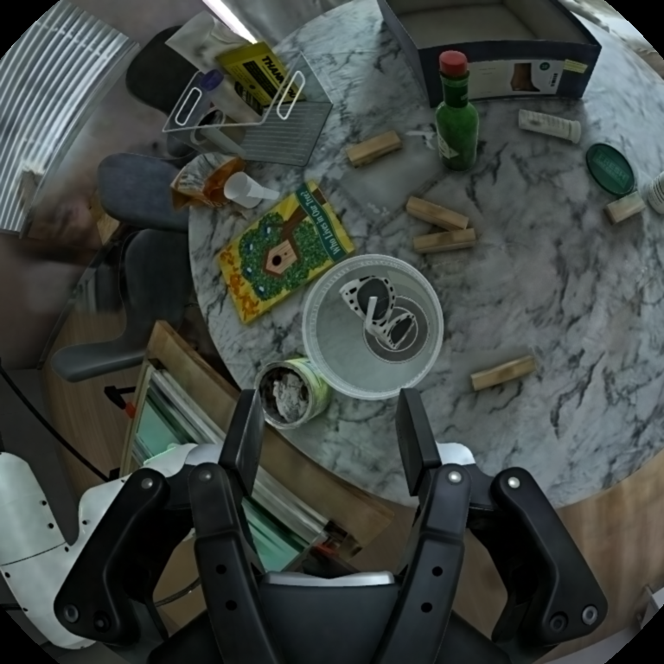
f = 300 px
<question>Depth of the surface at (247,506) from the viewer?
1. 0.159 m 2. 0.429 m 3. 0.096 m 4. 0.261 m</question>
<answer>2</answer>
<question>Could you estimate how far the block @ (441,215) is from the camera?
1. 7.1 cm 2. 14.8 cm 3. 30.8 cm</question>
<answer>3</answer>
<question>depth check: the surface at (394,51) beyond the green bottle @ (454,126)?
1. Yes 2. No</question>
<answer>1</answer>
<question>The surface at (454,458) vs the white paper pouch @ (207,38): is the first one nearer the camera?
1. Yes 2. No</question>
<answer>1</answer>
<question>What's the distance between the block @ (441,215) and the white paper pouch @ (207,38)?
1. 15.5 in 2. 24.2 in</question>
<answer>1</answer>
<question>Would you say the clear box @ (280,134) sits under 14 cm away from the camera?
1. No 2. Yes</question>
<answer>1</answer>
